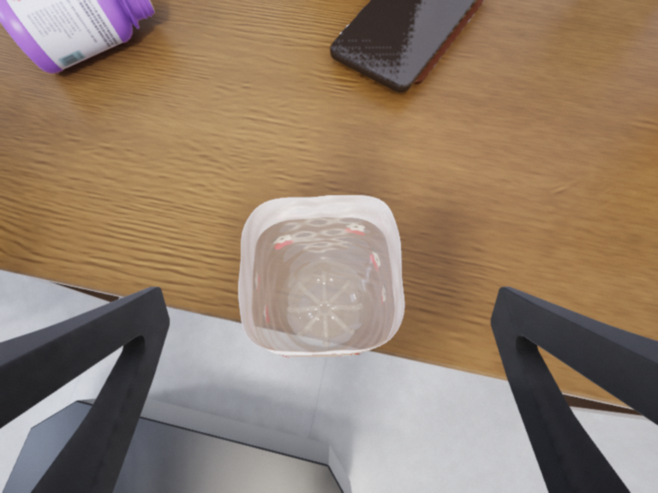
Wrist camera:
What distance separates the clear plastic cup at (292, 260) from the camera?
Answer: Roughly 219mm
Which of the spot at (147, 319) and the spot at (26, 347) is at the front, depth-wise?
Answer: The spot at (26, 347)
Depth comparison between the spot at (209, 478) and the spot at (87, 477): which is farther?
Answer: The spot at (209, 478)
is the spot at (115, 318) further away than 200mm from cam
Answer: No
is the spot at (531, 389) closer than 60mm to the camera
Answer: No
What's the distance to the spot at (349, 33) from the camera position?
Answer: Roughly 294mm
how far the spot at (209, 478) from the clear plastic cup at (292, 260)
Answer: Roughly 605mm
